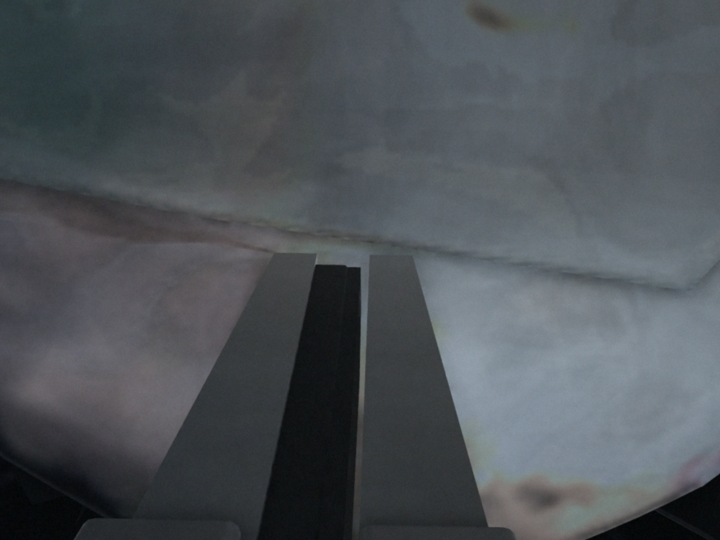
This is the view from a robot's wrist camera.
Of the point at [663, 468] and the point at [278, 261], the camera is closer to the point at [278, 261].
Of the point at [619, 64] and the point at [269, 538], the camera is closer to the point at [269, 538].
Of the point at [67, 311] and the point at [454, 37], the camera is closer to the point at [454, 37].
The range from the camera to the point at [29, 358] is 11.5 centimeters.
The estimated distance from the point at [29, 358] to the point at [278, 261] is 5.4 centimeters.
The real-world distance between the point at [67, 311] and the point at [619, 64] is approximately 7.4 centimeters.
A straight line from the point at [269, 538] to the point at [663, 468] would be 8.0 centimeters long.
